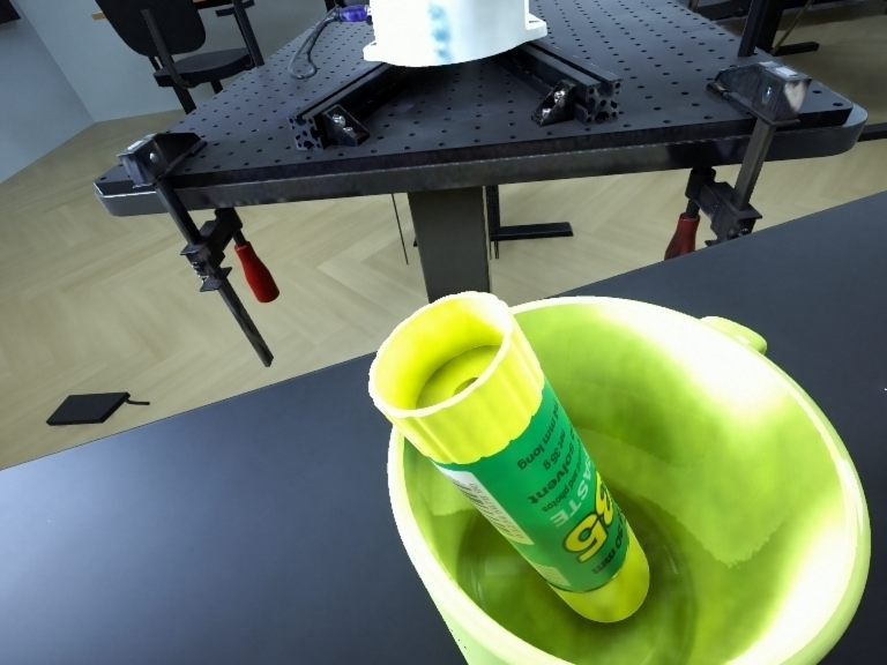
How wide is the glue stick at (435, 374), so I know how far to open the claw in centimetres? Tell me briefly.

Width-wise, the glue stick at (435, 374) comes in at 2.7cm.

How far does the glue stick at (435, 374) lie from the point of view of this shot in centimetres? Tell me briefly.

Seen from the camera, the glue stick at (435, 374) lies at a depth of 10.0cm.

